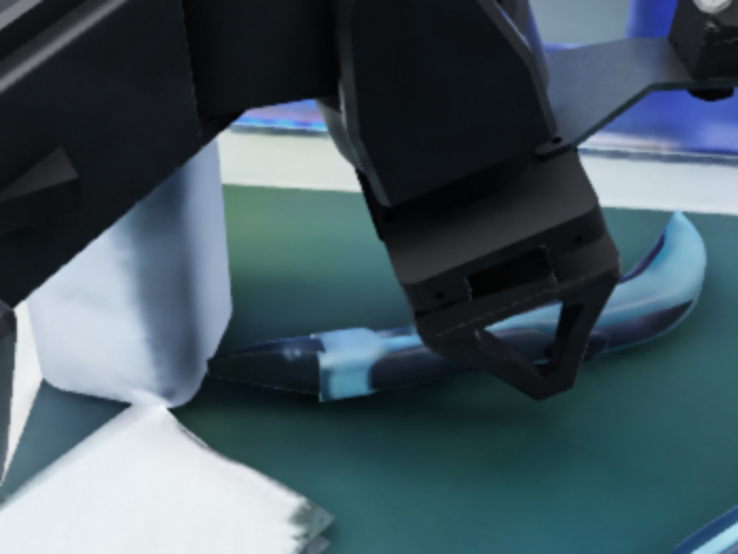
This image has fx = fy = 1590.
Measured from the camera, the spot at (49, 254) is 15.7 in away.
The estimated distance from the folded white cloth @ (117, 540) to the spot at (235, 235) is 6.4 in.
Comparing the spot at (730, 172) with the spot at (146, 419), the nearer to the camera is the spot at (146, 419).
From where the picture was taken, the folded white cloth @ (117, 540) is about 20.7 in away.
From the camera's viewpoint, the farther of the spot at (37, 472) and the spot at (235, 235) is the spot at (235, 235).
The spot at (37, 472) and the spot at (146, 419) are 1.7 in apart.
